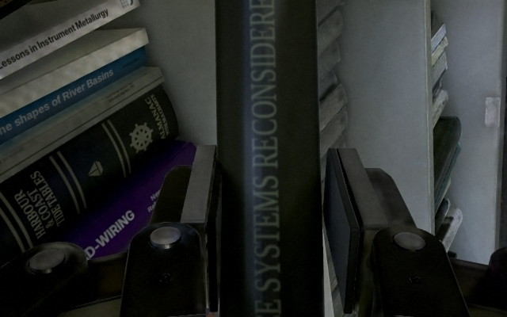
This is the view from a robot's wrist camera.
Q1. How far ahead along the tool axis is the thick black book at 87,173 from the TCP?
A1. Roughly 0.204 meters ahead of the tips.

Q2. teleop check: sideways distance from claw to the thick black book at 87,173?
A2. Looks like 0.129 meters left.

